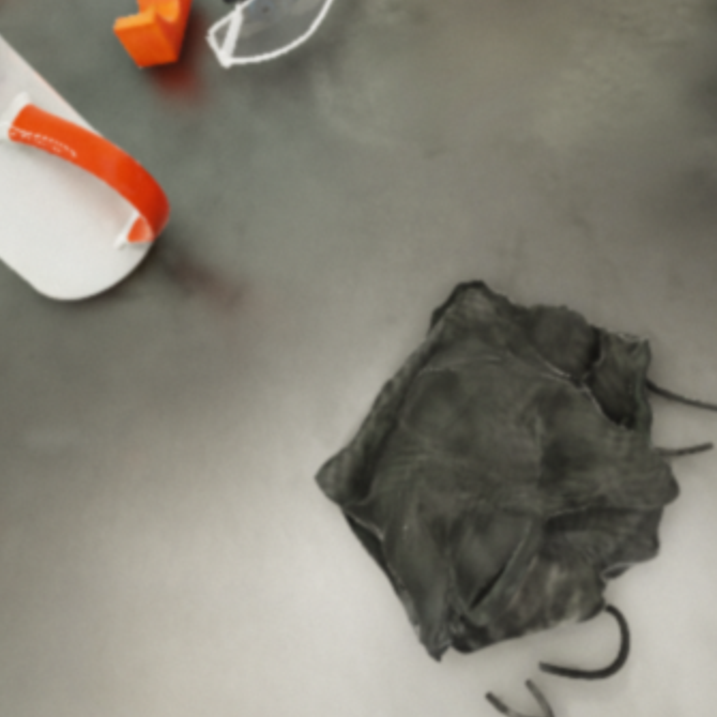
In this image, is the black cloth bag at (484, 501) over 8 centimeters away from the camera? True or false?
true
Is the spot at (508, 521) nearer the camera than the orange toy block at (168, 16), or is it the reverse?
That's the spot at (508, 521).
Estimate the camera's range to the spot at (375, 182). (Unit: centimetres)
Roughly 30.2 centimeters.
